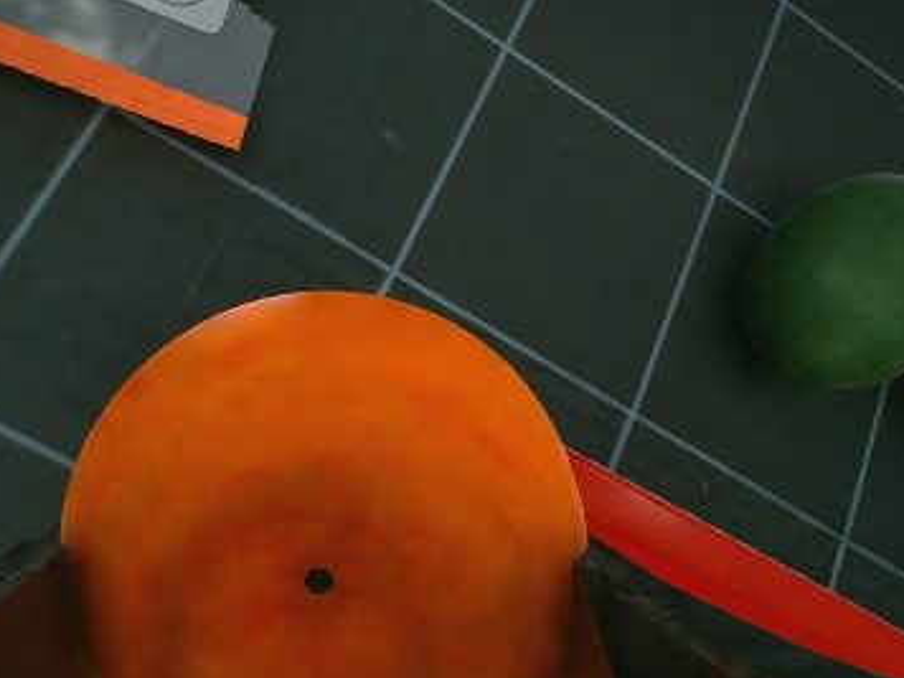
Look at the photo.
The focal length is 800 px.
(1) If I wanted my jaws lined up with the dark green fruit at (879, 239), how far would I slide sideways?
Solution: Right: 182 mm
(2) how far ahead along the gripper direction is the dark green fruit at (879, 239)
Solution: 140 mm
